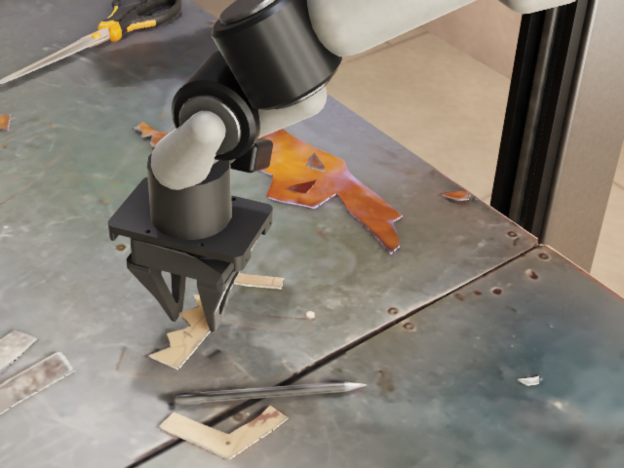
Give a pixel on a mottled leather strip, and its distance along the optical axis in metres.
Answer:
(61, 366), 0.835 metres

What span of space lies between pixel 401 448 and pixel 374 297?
0.521ft

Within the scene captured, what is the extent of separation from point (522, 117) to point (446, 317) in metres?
0.513

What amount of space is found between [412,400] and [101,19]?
64.8 centimetres

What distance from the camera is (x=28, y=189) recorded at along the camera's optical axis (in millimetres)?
1008

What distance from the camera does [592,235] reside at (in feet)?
4.657

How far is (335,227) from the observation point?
980mm

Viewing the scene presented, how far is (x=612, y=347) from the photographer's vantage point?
0.874 meters

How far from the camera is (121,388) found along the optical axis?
0.823 meters

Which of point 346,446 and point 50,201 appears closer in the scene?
point 346,446

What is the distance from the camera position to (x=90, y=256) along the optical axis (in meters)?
0.938

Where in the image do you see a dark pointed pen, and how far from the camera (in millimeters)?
(195, 396), 807 millimeters

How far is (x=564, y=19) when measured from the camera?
4.015ft

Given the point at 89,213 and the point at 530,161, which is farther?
the point at 530,161

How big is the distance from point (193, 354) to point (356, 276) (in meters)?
0.159

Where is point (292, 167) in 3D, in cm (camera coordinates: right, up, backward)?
(-1.9, 6.2, -104.4)

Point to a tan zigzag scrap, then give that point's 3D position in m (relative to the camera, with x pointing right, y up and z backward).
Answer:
(178, 352), at (-0.098, -0.087, -0.818)

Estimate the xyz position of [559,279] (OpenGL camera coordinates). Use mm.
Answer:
(207, -38, -936)

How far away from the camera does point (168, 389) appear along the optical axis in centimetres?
82.4

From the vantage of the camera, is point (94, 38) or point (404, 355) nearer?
point (404, 355)
